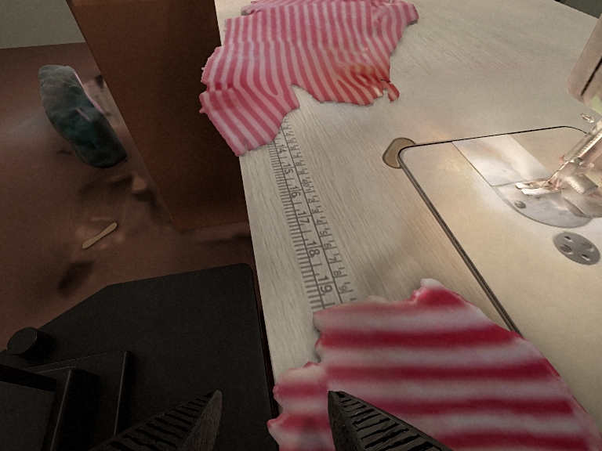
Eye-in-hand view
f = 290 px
<question>Is the sewing machine slide plate at (499, 167) in front of point (373, 409), as seen from the camera?</question>
<answer>no</answer>
<question>Is point (551, 403) in front of point (546, 258), as seen from the camera?</question>
<answer>yes</answer>
<question>Is point (356, 281) in front of point (20, 202), as seen from the camera?</question>
<answer>yes</answer>
<question>What's the z-distance of point (560, 344) from the camera?</question>
<answer>Point (560, 344) is at a depth of 15.5 centimetres.</answer>
<question>Where along the depth axis is point (248, 203), counting from the camera?</question>
<answer>The range from the camera to point (248, 203) is 20.2 centimetres.</answer>
<question>Estimate the true distance between point (248, 203) and the sewing machine slide plate at (499, 167).</question>
<answer>The distance of point (248, 203) from the sewing machine slide plate at (499, 167) is about 20.0 centimetres.</answer>
